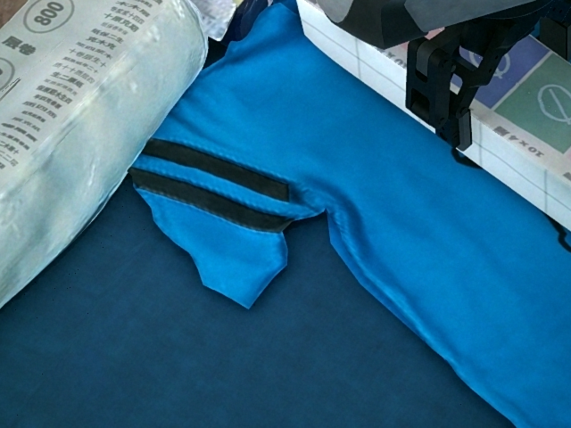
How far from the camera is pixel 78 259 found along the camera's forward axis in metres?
1.143

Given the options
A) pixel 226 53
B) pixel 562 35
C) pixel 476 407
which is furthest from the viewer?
pixel 226 53

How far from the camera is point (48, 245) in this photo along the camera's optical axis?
111.4cm

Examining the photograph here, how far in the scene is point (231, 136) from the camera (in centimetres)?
117.2

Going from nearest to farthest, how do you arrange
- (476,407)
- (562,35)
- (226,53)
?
(476,407) < (562,35) < (226,53)

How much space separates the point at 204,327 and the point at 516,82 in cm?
24.4

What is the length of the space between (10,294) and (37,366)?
0.155ft

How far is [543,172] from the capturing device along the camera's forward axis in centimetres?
108.0

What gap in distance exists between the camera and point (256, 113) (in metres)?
1.183

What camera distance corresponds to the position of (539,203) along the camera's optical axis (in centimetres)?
111.2

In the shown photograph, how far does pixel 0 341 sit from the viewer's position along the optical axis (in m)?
1.114

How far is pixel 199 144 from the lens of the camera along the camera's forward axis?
116.4cm

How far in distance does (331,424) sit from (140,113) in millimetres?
239

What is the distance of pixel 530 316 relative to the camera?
3.528 ft

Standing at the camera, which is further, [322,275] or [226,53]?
[226,53]

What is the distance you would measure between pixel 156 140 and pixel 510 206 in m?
0.233

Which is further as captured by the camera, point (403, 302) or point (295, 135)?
point (295, 135)

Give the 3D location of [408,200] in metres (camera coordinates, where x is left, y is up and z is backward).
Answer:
(-0.077, 0.009, -1.135)

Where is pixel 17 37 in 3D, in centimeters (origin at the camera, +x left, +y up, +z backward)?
(17.2, 11.3, -115.9)

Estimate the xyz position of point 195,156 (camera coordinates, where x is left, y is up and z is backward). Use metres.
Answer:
(0.057, 0.037, -1.159)

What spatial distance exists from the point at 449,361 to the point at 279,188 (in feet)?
0.547

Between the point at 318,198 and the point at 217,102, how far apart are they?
10.6 cm
